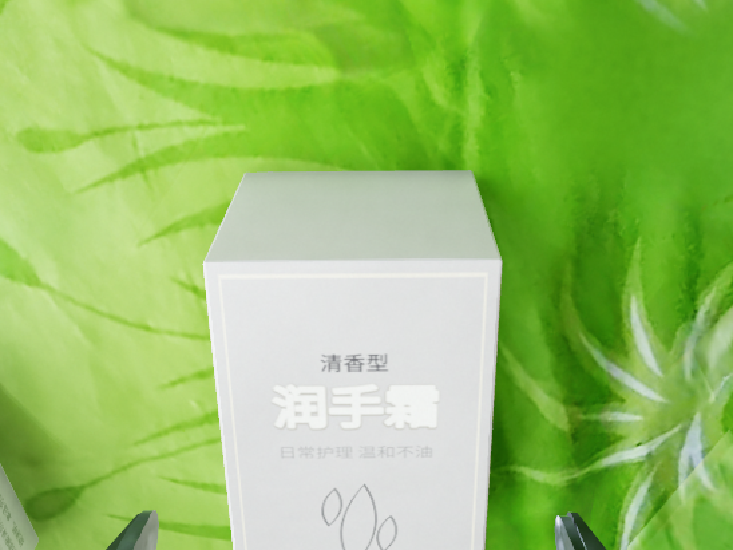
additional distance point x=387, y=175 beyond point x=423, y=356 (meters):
0.031
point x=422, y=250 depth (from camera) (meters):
0.139
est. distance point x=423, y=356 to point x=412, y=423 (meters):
0.014
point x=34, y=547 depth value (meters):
0.218
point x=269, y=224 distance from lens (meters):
0.151
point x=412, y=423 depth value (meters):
0.149
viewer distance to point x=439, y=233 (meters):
0.145
